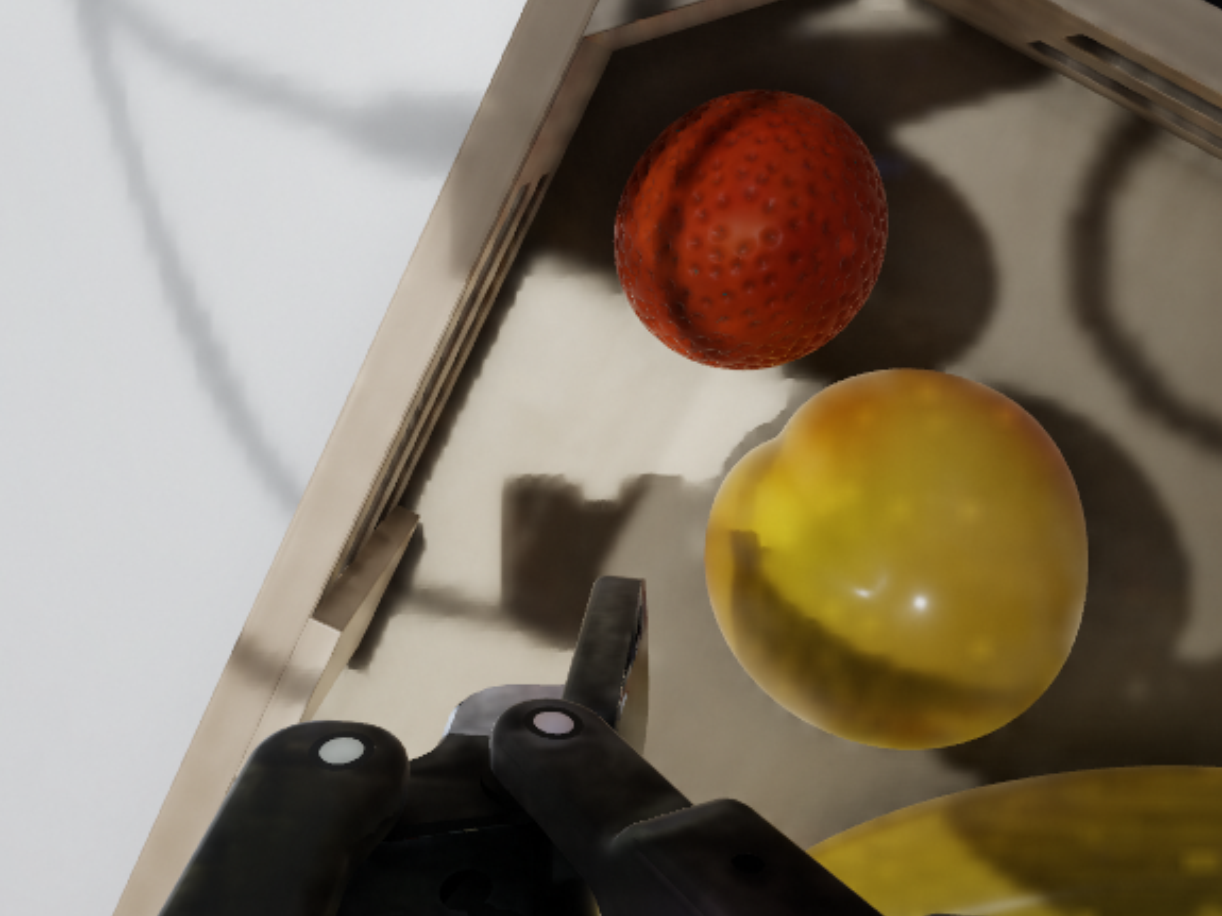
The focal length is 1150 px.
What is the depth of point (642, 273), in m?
0.169
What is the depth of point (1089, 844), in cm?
19.5
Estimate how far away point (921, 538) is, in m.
0.160
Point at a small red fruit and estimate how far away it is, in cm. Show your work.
Pixel: (723, 260)
Edges: (751, 89), (751, 369)
Size in pixels = 369 − 89 = 280 px
True size ≈ 4.2 cm
Depth = focal length × true size ÷ size in pixels = 1150 × 4.2 ÷ 280 = 17.2 cm
